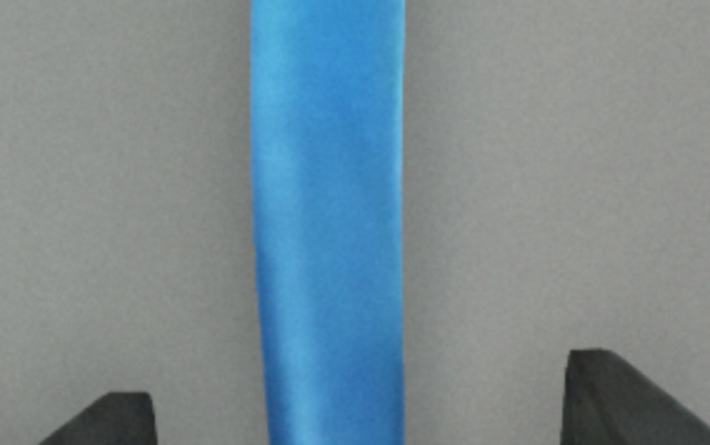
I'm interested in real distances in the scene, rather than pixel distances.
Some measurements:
* **the spot at <646, 68> → the spot at <303, 386> length:** 3.2cm
* **the spot at <131, 353> → the spot at <323, 246> length:** 1.7cm
* **the spot at <131, 353> camera depth:** 10.1cm
* **dist the spot at <673, 266> to the spot at <408, 436>:** 2.2cm
* **the spot at <646, 68> distance from viewpoint:** 9.7cm
